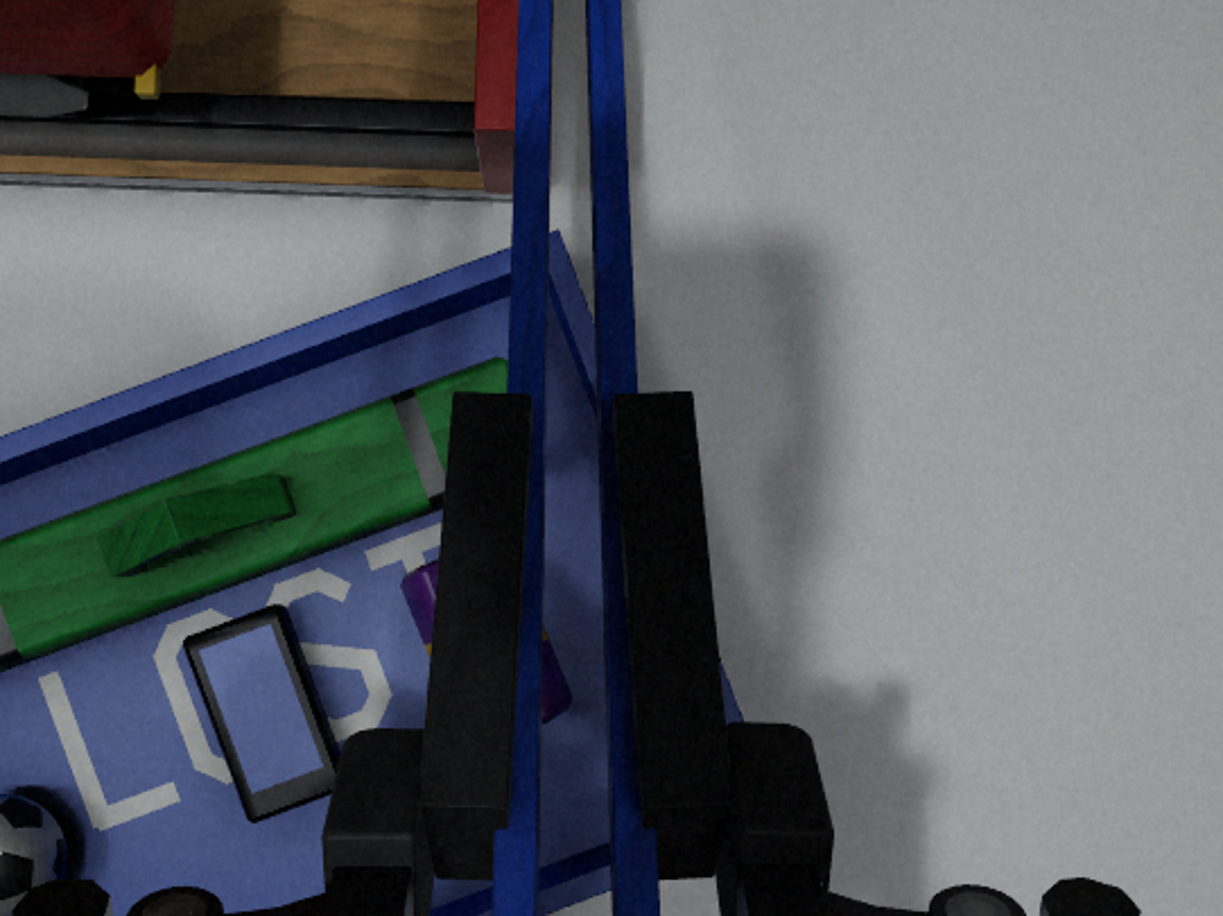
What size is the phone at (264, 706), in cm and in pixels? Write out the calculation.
True span ≈ 3.4 cm
Edge pixels: (232, 619), (300, 804)
Apparent span = sqrt((300 - 232)^2 + (804 - 619)^2) = 197 px
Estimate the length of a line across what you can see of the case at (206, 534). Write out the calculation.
True span ≈ 2.1 cm
Edge pixels: (183, 470), (226, 587)
Apparent span = sqrt((226 - 183)^2 + (587 - 470)^2) = 125 px
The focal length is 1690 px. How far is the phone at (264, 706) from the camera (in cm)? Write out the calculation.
Depth = focal length * true span / apparent span = 1690 * 3.4 / 197 = 29.2 cm
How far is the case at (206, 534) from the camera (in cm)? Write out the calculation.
Depth = focal length * true span / apparent span = 1690 * 2.1 / 125 = 28.4 cm
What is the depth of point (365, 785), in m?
0.150
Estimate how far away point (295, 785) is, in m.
0.288
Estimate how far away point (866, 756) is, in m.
0.302
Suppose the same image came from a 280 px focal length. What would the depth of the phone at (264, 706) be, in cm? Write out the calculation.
Depth = focal length * true span / apparent span = 280 * 3.4 / 197 = 4.8 cm
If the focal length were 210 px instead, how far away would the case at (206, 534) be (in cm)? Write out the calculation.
Depth = focal length * true span / apparent span = 210 * 2.1 / 125 = 3.5 cm
